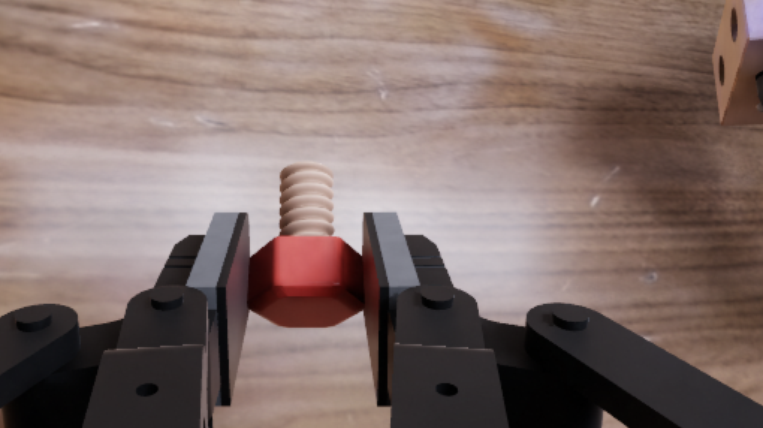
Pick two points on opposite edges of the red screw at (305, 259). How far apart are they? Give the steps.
Actual size ≈ 3.6 cm
Opposite edges: (305, 161), (305, 327)
Size in pixels = 327 - 161 = 166 px
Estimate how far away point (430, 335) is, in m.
0.103
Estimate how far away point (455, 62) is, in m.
0.294
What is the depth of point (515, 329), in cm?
11.4
